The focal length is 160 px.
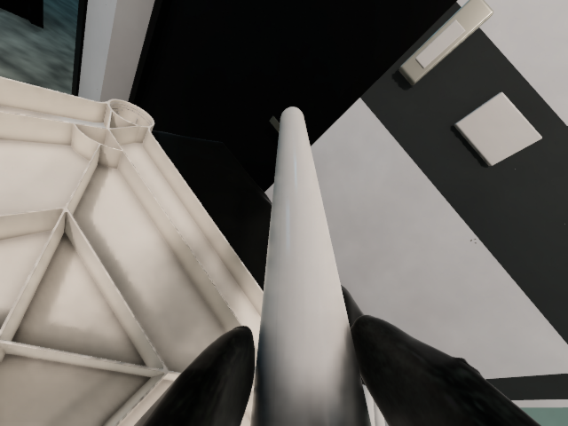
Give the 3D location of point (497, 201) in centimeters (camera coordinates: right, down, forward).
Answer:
(48.5, -2.5, 37.4)

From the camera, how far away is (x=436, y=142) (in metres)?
0.387

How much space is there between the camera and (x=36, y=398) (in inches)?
4.53

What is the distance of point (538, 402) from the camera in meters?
0.449

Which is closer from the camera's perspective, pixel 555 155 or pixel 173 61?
pixel 555 155

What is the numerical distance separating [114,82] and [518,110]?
4.776ft

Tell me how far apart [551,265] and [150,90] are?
5.225ft

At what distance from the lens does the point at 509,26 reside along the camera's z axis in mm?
305

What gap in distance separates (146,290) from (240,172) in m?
0.351

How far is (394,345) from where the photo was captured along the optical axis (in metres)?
0.044

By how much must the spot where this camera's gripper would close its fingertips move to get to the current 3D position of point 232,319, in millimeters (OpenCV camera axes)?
(-73, 86, 145)

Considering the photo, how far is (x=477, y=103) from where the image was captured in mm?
346

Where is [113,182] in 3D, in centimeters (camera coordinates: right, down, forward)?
(-23.6, -4.2, 22.8)

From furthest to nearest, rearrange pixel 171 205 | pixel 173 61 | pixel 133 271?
1. pixel 173 61
2. pixel 171 205
3. pixel 133 271

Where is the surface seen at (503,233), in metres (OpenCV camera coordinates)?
(0.513, 0.049, 0.384)

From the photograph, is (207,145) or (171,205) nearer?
(171,205)

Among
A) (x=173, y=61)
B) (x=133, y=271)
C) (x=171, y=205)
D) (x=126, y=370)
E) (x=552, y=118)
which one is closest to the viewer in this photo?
(x=126, y=370)

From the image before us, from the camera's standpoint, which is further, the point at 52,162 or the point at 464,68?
the point at 464,68

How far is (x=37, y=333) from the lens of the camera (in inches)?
5.07

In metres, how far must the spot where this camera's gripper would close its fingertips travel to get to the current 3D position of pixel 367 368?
0.022

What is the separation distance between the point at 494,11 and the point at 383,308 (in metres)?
0.736

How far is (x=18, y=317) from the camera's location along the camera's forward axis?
120 mm

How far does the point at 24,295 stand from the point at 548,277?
83.4cm

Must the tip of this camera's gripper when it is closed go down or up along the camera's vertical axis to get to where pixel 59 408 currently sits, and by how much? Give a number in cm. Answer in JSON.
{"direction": "down", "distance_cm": 9.4}

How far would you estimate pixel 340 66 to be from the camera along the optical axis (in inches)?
20.93

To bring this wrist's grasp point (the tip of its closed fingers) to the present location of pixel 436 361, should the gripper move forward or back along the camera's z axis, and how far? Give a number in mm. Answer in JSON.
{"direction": "back", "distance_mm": 28}

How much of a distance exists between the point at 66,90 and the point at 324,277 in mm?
1874
